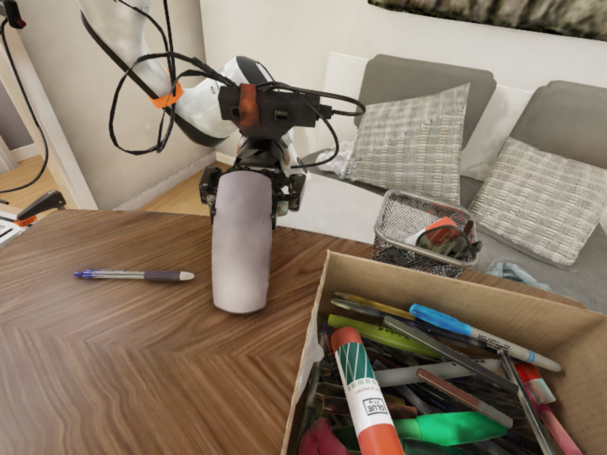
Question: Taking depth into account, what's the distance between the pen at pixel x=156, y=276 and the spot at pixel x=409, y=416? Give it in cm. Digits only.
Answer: 30.0

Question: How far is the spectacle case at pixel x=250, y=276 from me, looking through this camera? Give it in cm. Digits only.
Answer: 31.2

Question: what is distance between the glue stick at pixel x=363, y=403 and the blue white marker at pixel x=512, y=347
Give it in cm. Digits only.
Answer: 15.6

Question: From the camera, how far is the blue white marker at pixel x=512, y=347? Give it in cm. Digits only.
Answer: 24.9

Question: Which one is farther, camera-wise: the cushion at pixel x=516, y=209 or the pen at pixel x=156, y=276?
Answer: cushion

